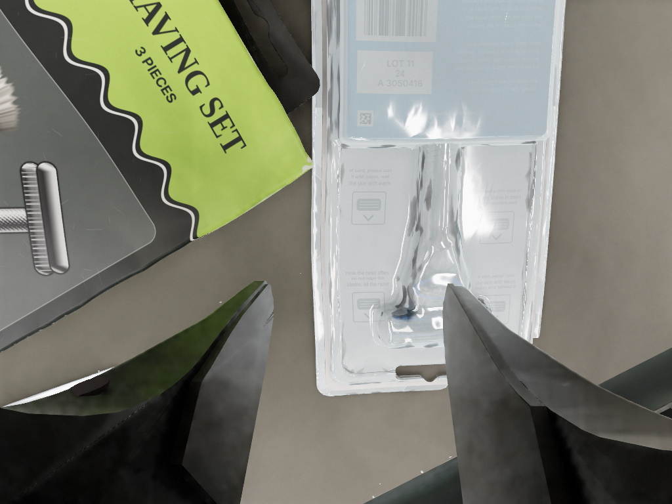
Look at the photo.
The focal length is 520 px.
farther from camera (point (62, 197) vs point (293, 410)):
point (293, 410)
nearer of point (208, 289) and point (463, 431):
point (463, 431)
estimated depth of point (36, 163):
16.1 centimeters
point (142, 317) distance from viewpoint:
22.8 centimeters
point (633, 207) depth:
24.0 centimeters
